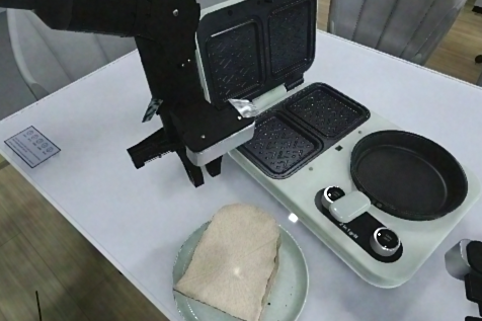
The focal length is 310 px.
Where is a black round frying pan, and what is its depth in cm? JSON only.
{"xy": [401, 166], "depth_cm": 50.6}
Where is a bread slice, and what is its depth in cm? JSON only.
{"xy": [220, 276], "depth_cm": 38.4}
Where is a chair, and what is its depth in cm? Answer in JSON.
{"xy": [385, 9], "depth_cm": 125.8}
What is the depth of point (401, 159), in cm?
51.5
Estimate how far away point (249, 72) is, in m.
0.538
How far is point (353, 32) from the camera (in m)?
1.349
